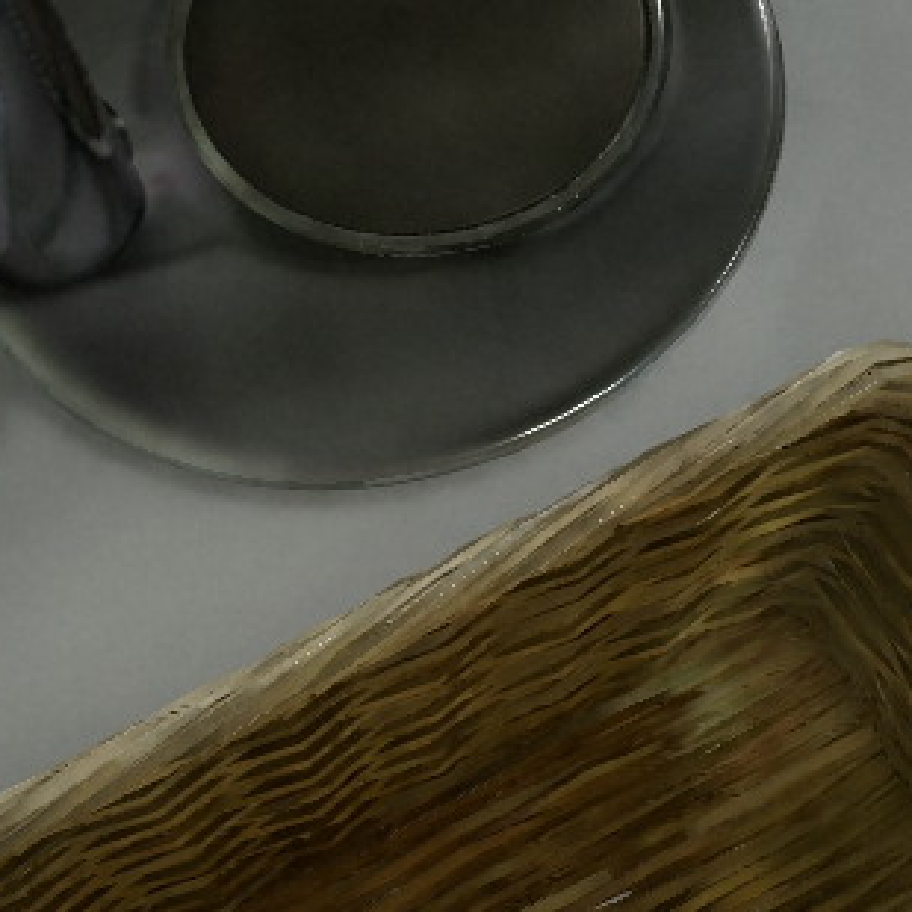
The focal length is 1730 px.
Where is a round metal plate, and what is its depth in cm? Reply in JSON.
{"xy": [458, 113], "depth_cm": 42.4}
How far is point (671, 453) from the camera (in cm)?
32.7
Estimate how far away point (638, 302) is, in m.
0.406
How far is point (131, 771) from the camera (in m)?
0.311
